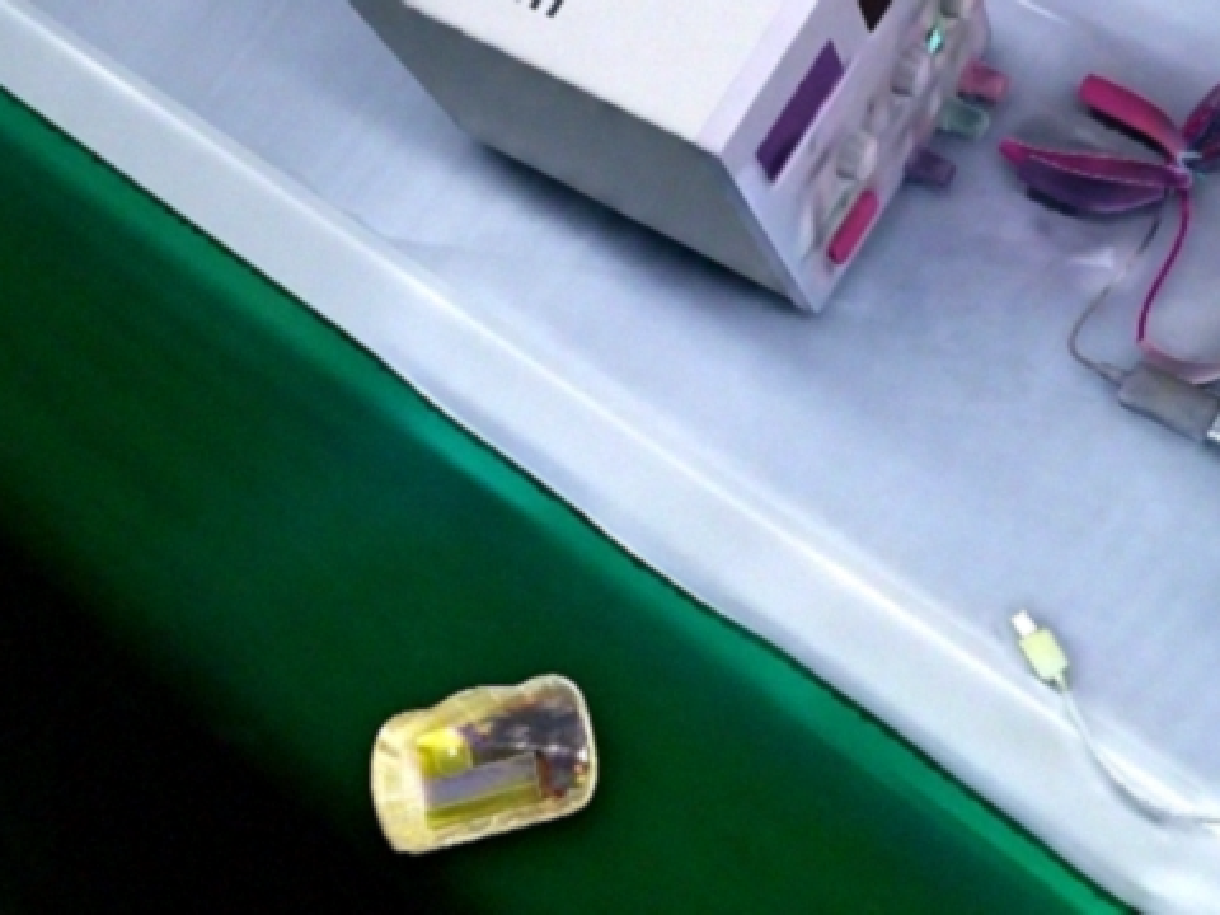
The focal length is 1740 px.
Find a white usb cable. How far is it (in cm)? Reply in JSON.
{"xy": [1053, 659], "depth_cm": 65.3}
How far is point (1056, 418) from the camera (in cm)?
68.8
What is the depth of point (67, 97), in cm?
89.4
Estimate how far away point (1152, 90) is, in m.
0.72
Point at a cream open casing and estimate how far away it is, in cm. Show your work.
Pixel: (552, 766)
Edge pixels: (371, 789), (591, 734)
Span in pixels = √((591 − 371)² + (789 − 734)²) = 227 px
True span ≈ 9.8 cm
Depth = focal length × true span / span in pixels = 1740 × 9.8 / 227 = 75.1 cm
